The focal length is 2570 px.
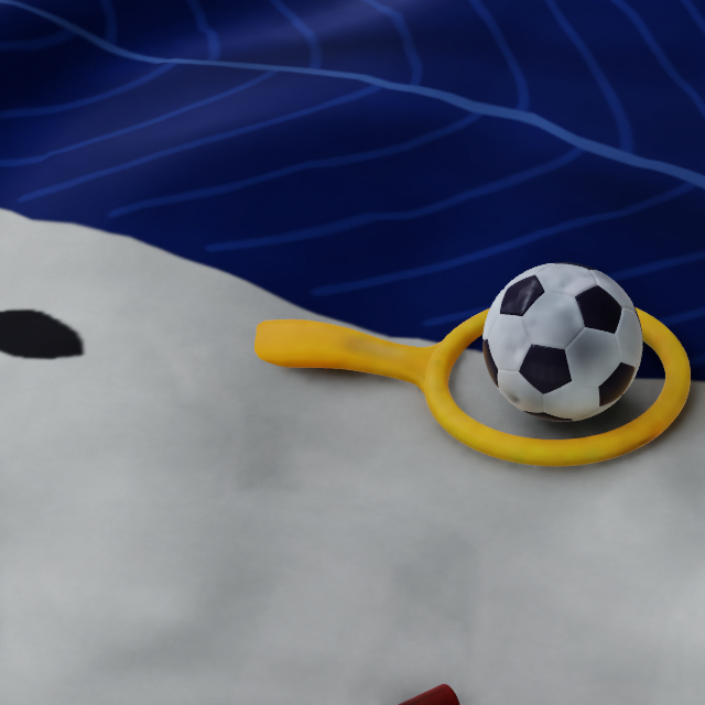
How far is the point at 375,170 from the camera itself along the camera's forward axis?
0.657 meters

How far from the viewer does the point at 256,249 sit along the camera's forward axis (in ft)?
2.083

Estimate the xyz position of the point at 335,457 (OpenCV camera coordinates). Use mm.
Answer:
(-4, 24, 579)

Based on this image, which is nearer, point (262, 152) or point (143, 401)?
point (143, 401)

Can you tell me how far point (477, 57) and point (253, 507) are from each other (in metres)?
0.190

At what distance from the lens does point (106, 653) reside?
0.526 meters

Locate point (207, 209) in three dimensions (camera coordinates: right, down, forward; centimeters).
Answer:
(-3.6, -3.6, 64.5)

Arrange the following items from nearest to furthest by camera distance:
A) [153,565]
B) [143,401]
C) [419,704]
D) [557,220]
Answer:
[419,704]
[153,565]
[143,401]
[557,220]

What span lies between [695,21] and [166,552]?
0.258m

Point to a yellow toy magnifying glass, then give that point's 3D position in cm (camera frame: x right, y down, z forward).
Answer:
[336,346], at (-0.4, -0.1, 60.3)

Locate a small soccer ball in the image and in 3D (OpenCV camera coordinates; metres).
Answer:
[535,328], at (0.040, -0.005, 0.564)

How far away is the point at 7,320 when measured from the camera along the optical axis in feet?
2.049

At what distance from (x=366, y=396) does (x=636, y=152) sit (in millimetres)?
119

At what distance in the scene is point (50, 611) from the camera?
537 millimetres

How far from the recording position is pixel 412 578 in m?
0.542

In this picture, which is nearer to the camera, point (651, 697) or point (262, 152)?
point (651, 697)

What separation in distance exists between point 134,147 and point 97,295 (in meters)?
0.062

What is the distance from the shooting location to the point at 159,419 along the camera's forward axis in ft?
1.928

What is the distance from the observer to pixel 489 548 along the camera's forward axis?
21.73 inches
